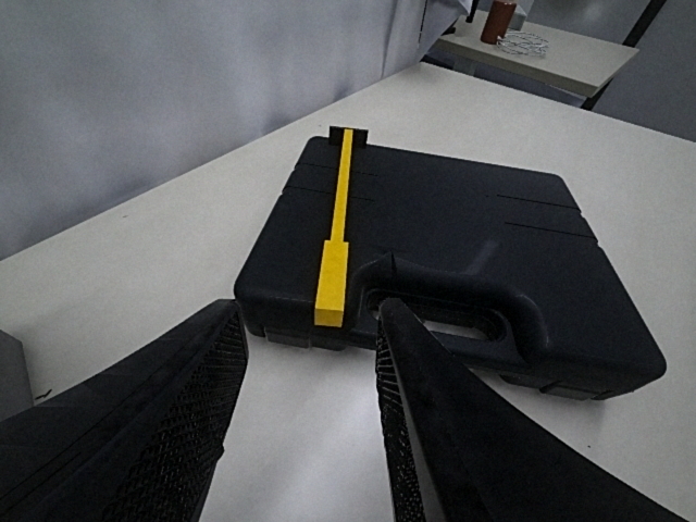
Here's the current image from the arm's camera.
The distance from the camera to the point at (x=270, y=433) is seven inches.
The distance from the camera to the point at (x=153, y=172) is thirteen inches.
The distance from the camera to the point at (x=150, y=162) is twelve inches.
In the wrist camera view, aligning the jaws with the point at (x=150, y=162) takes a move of eight inches left and one inch up.
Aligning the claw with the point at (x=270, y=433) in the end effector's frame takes one inch left and five inches down.
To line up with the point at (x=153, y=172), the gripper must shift left.
